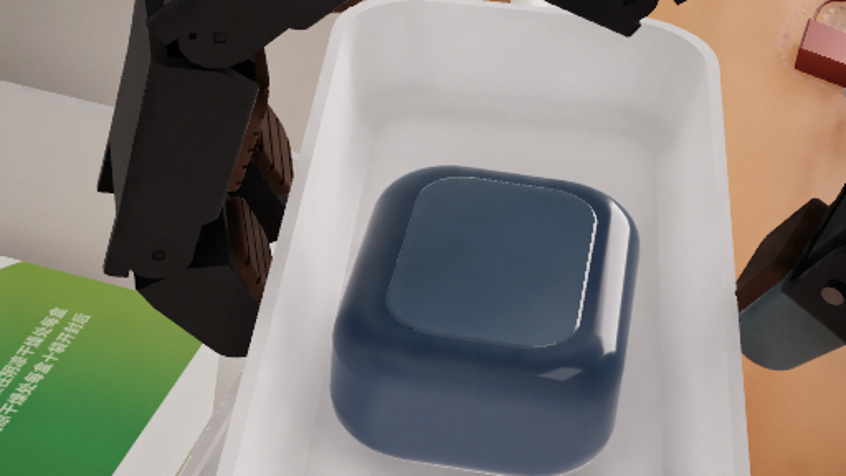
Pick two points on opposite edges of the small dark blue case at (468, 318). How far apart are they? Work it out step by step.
Physical size ≈ 4.7 cm
Edges: (342, 300), (627, 341)
Size in the image = √((627 − 342)² + (341 − 300)²) = 288 px
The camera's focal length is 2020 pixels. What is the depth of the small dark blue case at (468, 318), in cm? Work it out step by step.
Distance = focal length × physical size / size in the image = 2020 × 4.7 / 288 = 33.0 cm
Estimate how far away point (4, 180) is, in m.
0.472
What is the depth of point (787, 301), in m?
0.331
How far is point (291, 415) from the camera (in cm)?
33.5
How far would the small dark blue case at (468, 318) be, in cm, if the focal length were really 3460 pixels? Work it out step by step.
Distance = focal length × physical size / size in the image = 3460 × 4.7 / 288 = 56.5 cm
